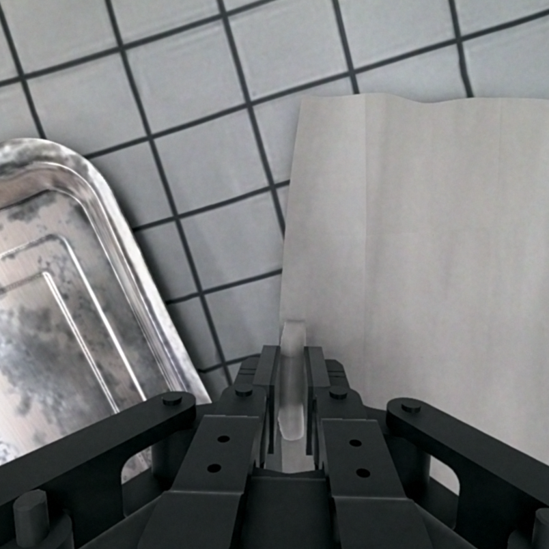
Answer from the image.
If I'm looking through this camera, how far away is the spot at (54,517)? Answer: The spot at (54,517) sits about 7.8cm away.
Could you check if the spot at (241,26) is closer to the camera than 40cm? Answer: Yes.
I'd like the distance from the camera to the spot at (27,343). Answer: About 20.6cm from the camera.
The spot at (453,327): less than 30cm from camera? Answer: Yes.
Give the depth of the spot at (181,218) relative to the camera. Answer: I'd say 19.4cm.
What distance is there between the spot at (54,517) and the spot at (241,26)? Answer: The distance is about 18.4cm.
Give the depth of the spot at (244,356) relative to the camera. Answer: 20.4cm.
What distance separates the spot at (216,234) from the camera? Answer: Maybe 19.4cm.
